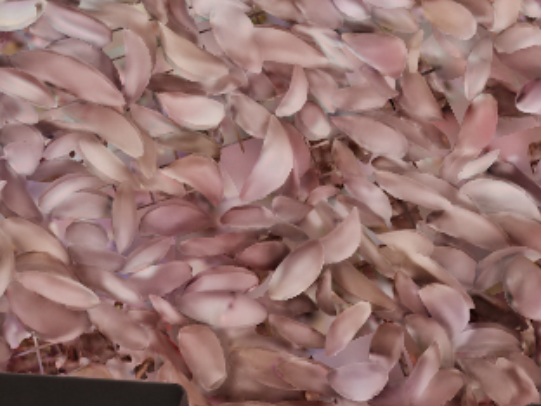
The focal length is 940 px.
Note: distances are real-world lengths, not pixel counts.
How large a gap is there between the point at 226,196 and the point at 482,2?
11.1 centimetres

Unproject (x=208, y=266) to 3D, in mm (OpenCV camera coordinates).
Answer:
(-20, 21, 310)

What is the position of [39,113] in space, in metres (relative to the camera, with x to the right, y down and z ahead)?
(-0.082, -0.032, 0.334)

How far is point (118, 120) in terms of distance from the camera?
0.320 meters

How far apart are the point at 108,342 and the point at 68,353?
0.028m

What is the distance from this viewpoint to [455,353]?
293 millimetres

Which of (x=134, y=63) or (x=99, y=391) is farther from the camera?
(x=134, y=63)

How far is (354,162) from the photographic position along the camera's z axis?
1.049 ft

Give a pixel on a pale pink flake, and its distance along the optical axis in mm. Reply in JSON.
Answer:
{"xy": [14, 87], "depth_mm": 313}

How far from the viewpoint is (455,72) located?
13.33 inches

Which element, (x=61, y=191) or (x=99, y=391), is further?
(x=61, y=191)

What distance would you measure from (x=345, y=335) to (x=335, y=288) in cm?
1.9

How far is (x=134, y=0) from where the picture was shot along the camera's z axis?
1.116 feet

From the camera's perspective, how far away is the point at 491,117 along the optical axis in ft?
1.052

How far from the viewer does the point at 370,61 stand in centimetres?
32.5

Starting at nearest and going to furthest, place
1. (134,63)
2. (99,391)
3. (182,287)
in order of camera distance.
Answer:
(99,391) < (182,287) < (134,63)

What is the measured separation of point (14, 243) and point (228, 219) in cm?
6.9

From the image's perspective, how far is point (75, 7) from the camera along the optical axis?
1.113 feet
